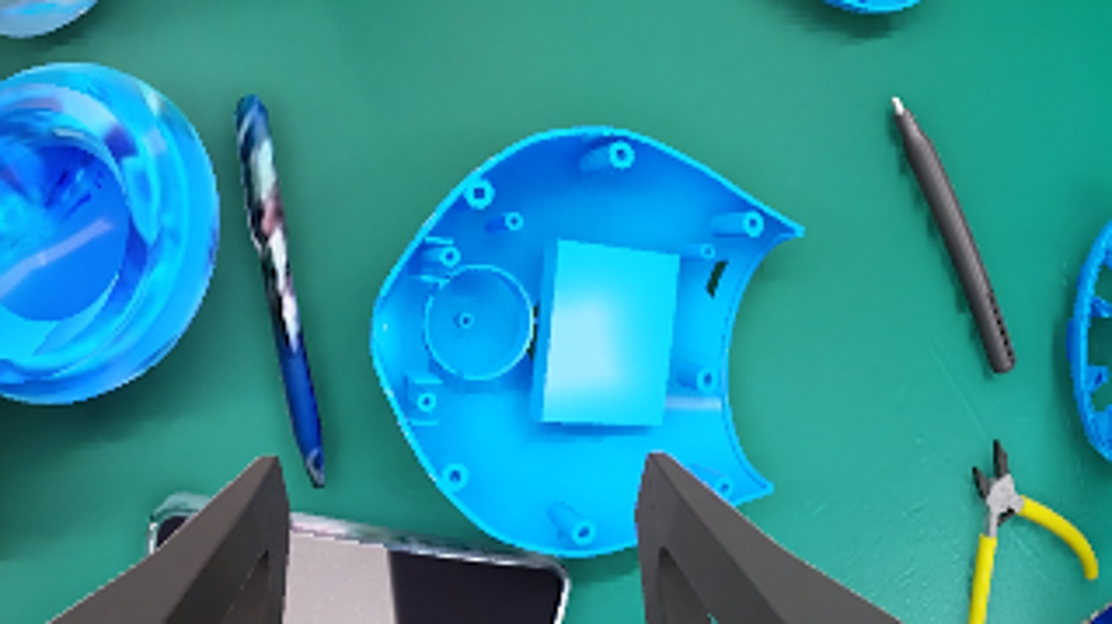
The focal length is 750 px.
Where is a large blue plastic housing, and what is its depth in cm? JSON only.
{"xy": [604, 406], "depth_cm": 26.0}
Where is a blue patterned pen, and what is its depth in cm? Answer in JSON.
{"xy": [259, 203], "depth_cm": 24.9}
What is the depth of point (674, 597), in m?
0.101
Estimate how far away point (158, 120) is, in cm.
19.9
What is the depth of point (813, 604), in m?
0.066
